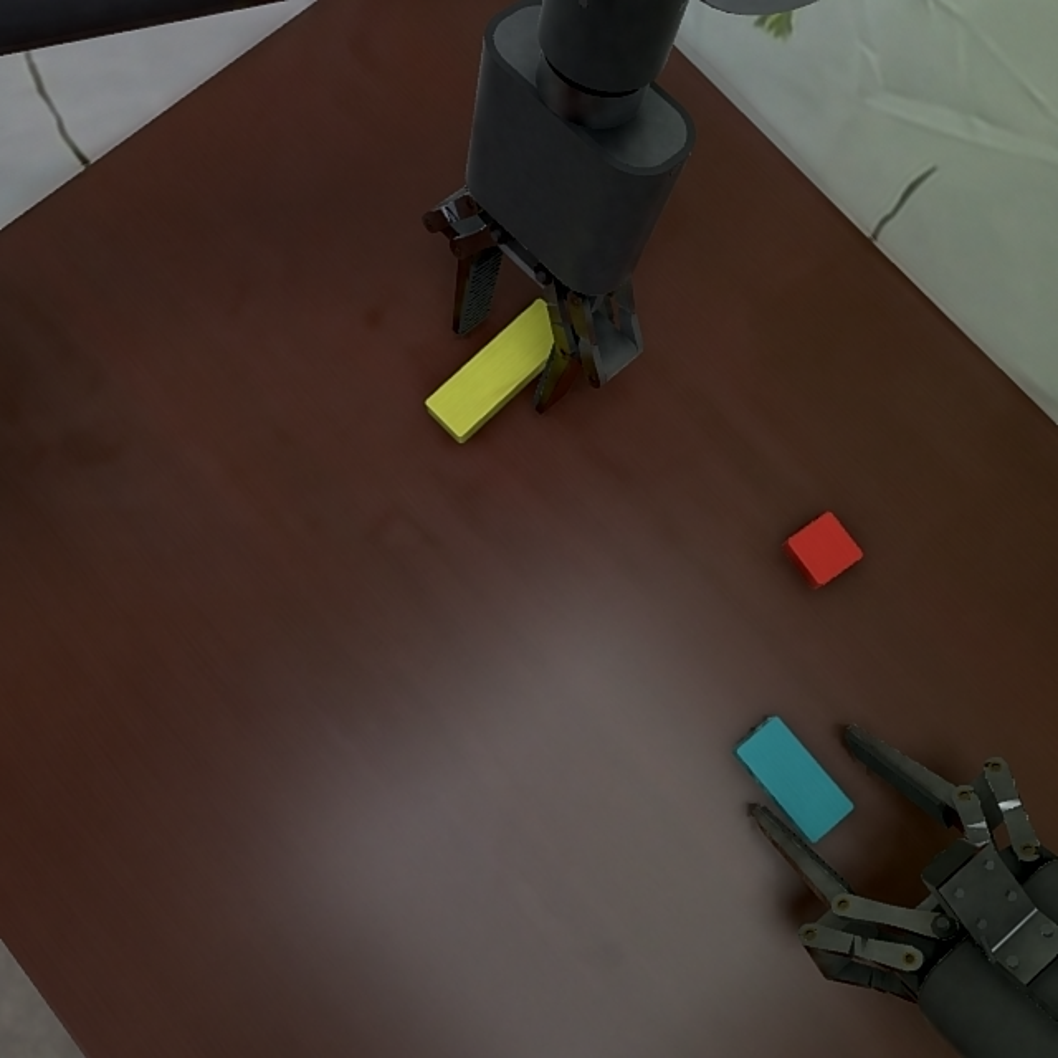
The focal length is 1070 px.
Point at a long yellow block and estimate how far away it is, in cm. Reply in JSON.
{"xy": [501, 356], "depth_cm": 59.0}
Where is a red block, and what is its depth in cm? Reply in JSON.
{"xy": [837, 552], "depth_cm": 56.4}
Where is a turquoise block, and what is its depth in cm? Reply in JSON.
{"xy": [824, 799], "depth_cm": 53.8}
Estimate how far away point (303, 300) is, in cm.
61.1
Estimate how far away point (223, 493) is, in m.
0.586
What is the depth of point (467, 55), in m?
0.645
